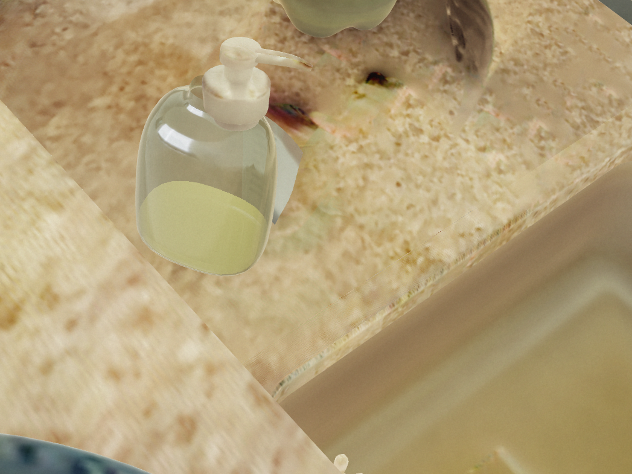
How distant is the clear soap pump bottle at (203,193) from pixel (209,113) (centimeters)? Just the number.
4.8
please estimate depth for pixel (489,467)
In centimeters, please. Just the number.
71.8
I want to know how far the clear soap pump bottle at (203,193) is from the camera. In centimeters, please. Just the number.
58.1
